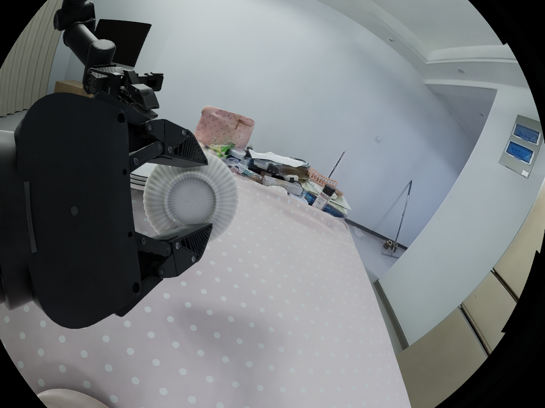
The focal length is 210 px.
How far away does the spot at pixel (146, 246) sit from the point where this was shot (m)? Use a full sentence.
The spot at pixel (146, 246) is at a depth of 0.093 m.
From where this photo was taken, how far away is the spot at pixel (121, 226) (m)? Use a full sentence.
The spot at pixel (121, 226) sits 0.064 m from the camera.
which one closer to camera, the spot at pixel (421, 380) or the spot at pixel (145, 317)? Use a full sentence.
In the depth comparison of the spot at pixel (421, 380) and the spot at pixel (145, 317), the closer one is the spot at pixel (145, 317).
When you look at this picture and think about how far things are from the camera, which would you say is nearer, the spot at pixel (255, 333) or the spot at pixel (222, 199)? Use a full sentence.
Of the spot at pixel (255, 333) and the spot at pixel (222, 199), nearest the camera position is the spot at pixel (222, 199).
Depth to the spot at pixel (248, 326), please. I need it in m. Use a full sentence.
From the lens, the spot at pixel (248, 326) is about 0.256 m away.
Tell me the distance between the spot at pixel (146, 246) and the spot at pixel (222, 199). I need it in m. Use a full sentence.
The segment joining the spot at pixel (146, 246) and the spot at pixel (222, 199) has a length of 0.118 m.
